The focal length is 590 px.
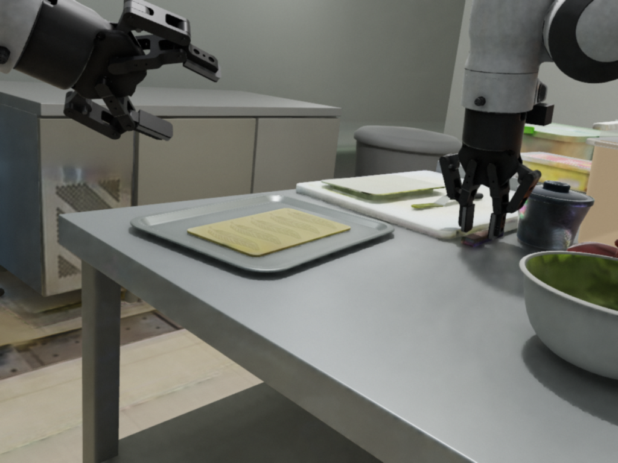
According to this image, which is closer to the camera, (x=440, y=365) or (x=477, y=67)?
(x=440, y=365)

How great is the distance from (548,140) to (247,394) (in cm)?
80.6

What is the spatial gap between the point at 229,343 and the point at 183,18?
0.29 metres

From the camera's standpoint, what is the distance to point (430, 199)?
1.00 meters

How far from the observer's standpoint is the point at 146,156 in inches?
86.33

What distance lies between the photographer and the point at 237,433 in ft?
3.04

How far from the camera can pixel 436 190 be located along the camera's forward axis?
1084mm

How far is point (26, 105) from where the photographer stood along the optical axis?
1.93 meters

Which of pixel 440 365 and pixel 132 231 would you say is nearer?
pixel 440 365

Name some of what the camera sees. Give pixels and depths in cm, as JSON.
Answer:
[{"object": "rounded rectangular slab", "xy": [391, 187], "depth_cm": 99.2}, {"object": "dark lidded container", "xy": [555, 231], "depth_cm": 81.2}, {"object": "yellow silicone leaf mould", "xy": [290, 222], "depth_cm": 80.2}, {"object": "fruit mix container", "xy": [547, 161], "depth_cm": 109.5}, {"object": "steel tray", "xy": [195, 216], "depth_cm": 79.4}]

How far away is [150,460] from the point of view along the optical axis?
846 millimetres

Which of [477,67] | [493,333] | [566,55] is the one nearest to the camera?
[493,333]

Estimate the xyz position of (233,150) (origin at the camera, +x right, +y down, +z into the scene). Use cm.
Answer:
(-31.6, -34.1, 249.4)

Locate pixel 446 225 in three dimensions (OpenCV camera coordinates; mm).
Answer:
(195, -8, 844)

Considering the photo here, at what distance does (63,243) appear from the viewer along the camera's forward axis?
749 mm

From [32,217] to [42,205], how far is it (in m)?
0.10

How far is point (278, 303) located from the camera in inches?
21.72

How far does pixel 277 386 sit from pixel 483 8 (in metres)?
0.49
